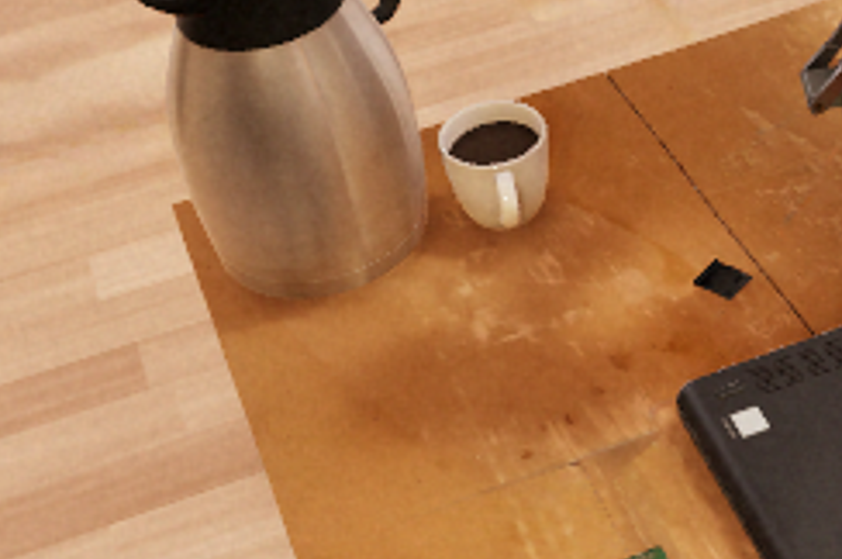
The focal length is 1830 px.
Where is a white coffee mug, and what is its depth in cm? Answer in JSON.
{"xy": [488, 167], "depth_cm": 108.6}
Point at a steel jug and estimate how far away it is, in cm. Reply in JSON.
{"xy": [267, 91], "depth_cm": 100.9}
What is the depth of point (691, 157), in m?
1.174
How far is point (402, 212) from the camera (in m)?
1.093
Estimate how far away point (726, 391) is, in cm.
97.1
